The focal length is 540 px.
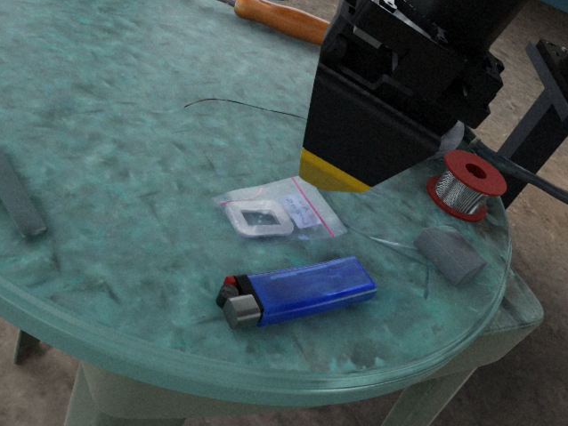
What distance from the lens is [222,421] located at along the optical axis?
695 millimetres

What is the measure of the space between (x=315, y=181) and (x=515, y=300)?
0.588 feet

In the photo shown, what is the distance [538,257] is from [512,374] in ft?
1.346

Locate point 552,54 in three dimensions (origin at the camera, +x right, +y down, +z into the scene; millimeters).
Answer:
(330, -195, 660)

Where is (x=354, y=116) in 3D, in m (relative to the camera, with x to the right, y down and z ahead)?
(0.029, -0.039, 0.217)

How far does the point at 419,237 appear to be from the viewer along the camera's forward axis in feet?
1.039

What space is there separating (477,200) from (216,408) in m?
0.215

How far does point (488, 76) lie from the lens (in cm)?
18.9

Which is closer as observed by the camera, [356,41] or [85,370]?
[356,41]

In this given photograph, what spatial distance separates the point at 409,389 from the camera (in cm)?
47.1

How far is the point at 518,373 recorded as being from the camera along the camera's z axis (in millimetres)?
951

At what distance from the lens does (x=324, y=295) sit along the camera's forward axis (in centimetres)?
25.2

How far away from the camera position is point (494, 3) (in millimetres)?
193

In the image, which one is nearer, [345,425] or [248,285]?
[248,285]

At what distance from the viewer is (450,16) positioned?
0.643ft

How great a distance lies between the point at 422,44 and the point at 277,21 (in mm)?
317

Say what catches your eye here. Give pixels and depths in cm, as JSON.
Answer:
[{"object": "grey block", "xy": [465, 257], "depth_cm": 30.6}, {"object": "clear zip bag", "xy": [290, 220], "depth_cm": 29.4}, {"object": "blue lighter", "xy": [357, 286], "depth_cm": 26.3}, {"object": "red solder spool", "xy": [478, 188], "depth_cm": 34.7}, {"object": "flat grey strip", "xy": [18, 209], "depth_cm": 23.5}]

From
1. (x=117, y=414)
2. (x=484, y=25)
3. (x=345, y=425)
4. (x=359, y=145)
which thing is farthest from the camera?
(x=345, y=425)
